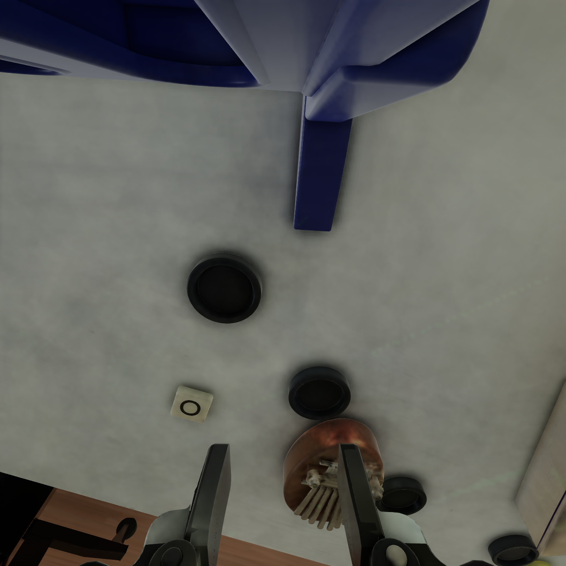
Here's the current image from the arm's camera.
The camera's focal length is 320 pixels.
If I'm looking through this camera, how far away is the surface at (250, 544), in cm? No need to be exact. 141 cm
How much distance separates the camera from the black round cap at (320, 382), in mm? 161 mm
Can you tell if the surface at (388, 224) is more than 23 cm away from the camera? no
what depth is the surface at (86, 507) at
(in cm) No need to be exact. 130 cm
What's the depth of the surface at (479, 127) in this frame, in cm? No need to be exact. 11 cm
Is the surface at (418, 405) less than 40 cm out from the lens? yes
